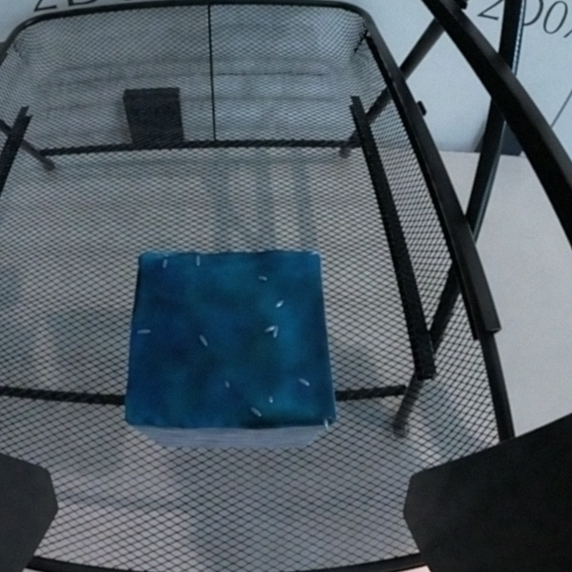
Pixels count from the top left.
Judging by eye, the blue cube at (199, 329) is 0.123 m from the camera.
The estimated depth of the black mesh rack at (520, 112) from the camera is 0.131 m.
The camera is separated from the spot at pixel (544, 303) by 0.340 m.
Measured from the camera, the spot at pixel (28, 3) is 0.249 m away.
Looking through the camera, the spot at pixel (508, 301) is about 0.337 m away.
Seen from the camera, the spot at pixel (71, 530) lies at a depth of 0.226 m.
The camera's distance to the spot at pixel (358, 287) comes out to 0.331 m.
Measured from the camera, the spot at pixel (223, 244) is 0.338 m away.
